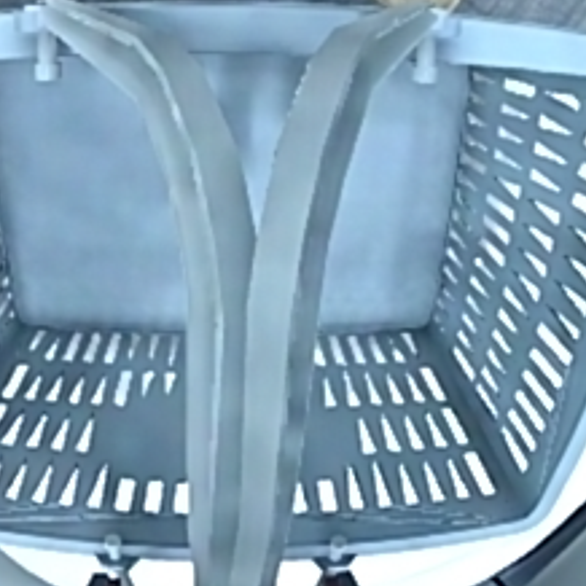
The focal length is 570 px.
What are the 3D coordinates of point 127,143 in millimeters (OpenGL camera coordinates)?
(-109, 98, -357)

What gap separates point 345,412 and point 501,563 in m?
0.508

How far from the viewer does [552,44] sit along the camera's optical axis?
0.563 ft

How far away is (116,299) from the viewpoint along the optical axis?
417mm

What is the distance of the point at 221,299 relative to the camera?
0.226 feet

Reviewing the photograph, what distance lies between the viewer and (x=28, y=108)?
33.5cm

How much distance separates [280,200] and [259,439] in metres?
0.036

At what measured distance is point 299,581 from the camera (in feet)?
2.162

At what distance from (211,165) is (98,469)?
0.990 ft

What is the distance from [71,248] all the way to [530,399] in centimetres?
32.3

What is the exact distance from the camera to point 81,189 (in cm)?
36.9

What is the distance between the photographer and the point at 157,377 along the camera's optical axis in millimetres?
393

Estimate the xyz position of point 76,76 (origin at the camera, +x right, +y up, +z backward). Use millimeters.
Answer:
(-138, 137, -329)

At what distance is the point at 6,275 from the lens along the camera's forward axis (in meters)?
0.389
